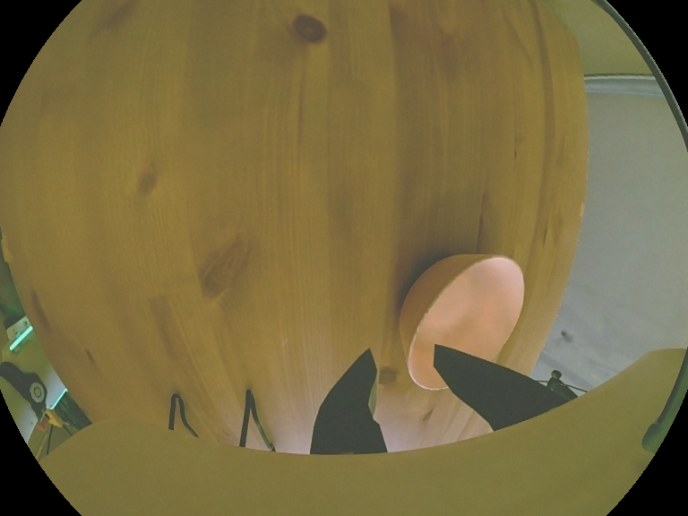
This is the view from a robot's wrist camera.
> Give the depth of the spot at (416,64) relative to the camera. (in millimeters)
146 mm
> Quick check: how far is the black wire stand at (248,405) from the spot at (344,221), in millimeters?
165 mm
> Checking: how far is the spot at (344,221) from my camera right now, in millimeters?
172 mm
> Let me know the depth of the black wire stand at (248,405). (in millimeters)
173 mm
> Does the spot at (309,189) appear closer to the camera than the spot at (305,319) in this picture?
yep
